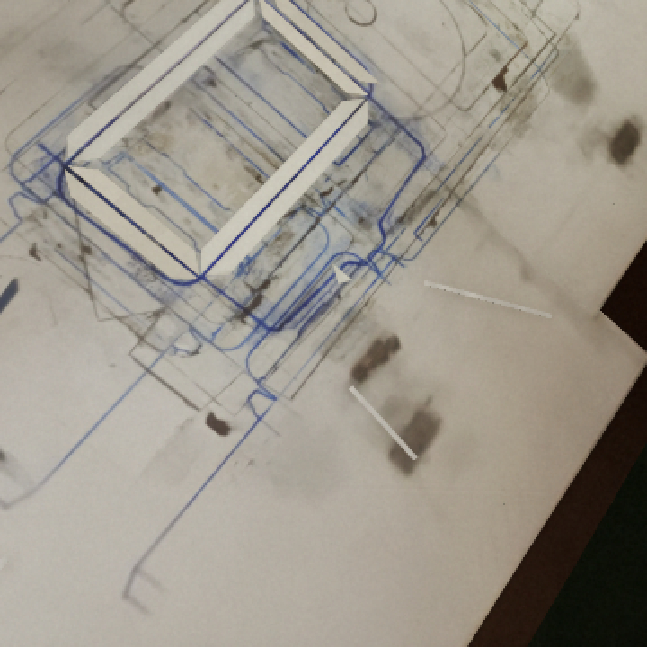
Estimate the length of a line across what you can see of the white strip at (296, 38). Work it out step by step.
True size ~ 7.9 cm
Edge pixels: (260, 6), (358, 95)
Apparent size = sqrt((358 - 260)**2 + (95 - 6)**2) = 132 px
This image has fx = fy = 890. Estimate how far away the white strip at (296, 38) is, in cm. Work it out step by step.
Depth = focal length * true size / apparent size = 890 * 7.9 / 132 = 53.3 cm
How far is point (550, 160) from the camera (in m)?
0.599
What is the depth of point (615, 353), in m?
0.582
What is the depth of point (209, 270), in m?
0.491
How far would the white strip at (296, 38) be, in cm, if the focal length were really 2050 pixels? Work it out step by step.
Depth = focal length * true size / apparent size = 2050 * 7.9 / 132 = 122.7 cm
